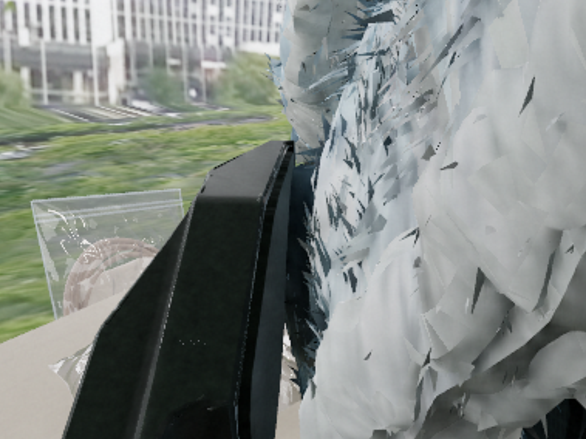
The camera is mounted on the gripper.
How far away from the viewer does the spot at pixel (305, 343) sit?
Approximately 91 mm
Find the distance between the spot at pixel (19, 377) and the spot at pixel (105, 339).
Approximately 529 mm
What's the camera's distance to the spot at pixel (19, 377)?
Approximately 556 mm
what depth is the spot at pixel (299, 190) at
Approximately 98 mm
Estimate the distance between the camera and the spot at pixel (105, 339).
Approximately 71 mm
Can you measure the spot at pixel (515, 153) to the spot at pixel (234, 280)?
Approximately 42 mm
